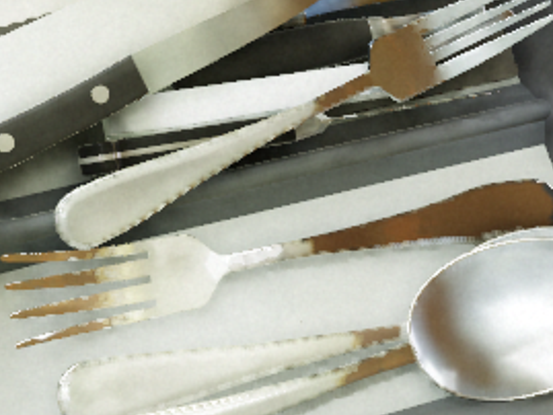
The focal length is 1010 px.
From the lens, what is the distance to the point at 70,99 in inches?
14.29

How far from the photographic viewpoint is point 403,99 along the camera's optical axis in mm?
407

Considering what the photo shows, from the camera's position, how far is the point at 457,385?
390 mm

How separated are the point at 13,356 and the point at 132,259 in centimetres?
5.6

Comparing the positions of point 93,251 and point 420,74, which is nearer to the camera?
point 93,251

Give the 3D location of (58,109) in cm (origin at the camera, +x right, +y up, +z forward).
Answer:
(-7.9, 3.5, 36.2)

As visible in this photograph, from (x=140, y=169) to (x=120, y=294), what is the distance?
0.152ft

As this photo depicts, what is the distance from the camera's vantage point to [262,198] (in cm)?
39.5

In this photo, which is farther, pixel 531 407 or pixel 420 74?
pixel 420 74

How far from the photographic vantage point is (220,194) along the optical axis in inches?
15.28

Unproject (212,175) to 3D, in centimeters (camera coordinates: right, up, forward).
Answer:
(-2.4, 1.2, 38.1)

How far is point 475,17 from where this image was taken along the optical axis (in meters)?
0.41

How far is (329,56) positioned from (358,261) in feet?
0.27

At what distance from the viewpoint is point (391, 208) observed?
41.0 centimetres

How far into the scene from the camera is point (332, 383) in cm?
37.3

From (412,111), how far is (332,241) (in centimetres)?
7.0
